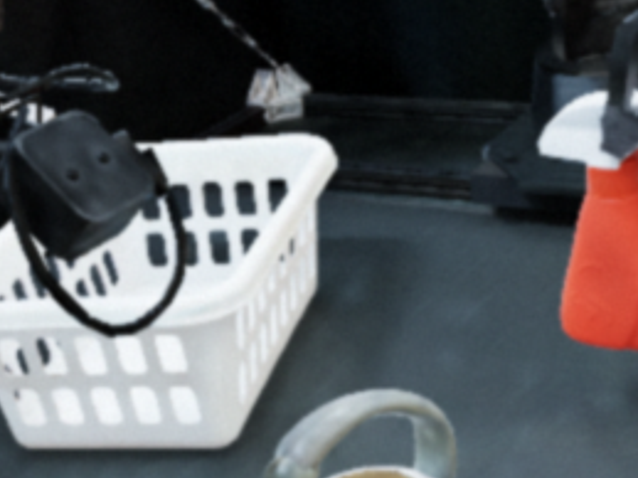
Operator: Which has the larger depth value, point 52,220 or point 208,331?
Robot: That would be point 208,331.
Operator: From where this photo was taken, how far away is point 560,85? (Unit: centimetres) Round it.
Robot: Roughly 104 centimeters.
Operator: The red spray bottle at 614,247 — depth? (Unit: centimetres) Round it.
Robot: The camera is 74 centimeters from the red spray bottle at 614,247.
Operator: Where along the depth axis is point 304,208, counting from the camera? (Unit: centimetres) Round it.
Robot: 89 centimeters or so.
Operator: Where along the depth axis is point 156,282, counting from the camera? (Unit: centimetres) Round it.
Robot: I'd estimate 105 centimeters.
